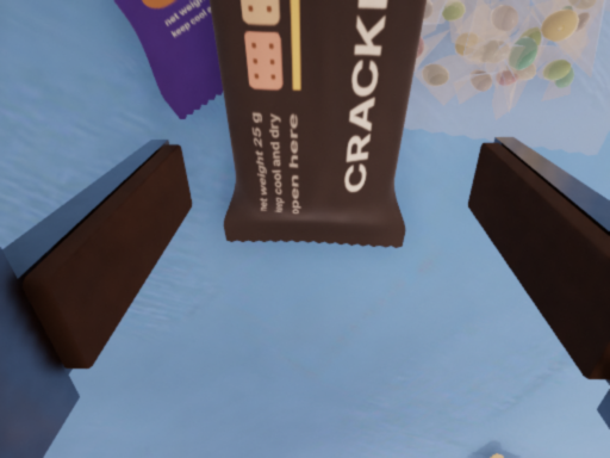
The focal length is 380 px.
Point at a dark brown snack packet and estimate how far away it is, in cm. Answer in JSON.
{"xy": [291, 73], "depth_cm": 7.6}
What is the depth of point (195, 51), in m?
0.09
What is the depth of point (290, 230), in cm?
11.7
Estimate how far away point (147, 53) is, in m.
0.09
